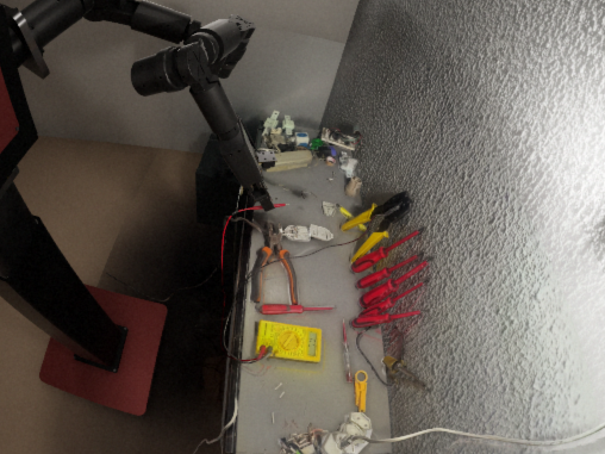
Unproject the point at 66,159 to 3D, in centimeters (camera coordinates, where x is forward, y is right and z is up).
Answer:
(152.2, -143.1, 39.0)

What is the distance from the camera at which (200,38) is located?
429mm

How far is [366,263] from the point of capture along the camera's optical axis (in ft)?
2.302

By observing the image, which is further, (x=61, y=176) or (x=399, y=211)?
(x=61, y=176)

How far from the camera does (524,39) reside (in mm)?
333

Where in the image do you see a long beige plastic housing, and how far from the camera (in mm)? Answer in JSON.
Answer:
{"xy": [297, 159], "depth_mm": 868}

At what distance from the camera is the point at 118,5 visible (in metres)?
0.471

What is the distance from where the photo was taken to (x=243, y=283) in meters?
0.667

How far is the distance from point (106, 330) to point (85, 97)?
1.332m

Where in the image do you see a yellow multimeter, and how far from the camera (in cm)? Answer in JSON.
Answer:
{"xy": [294, 336], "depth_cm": 59.9}

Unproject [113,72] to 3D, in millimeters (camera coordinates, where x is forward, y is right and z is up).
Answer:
(1312, -982, 797)

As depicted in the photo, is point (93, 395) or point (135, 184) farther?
point (135, 184)

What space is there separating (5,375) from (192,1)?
5.950ft

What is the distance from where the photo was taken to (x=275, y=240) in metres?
0.717

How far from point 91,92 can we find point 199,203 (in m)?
0.951

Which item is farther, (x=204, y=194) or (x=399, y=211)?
(x=204, y=194)

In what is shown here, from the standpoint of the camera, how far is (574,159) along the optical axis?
0.893 feet

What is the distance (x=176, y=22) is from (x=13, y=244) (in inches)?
22.13

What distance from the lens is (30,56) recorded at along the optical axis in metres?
0.348
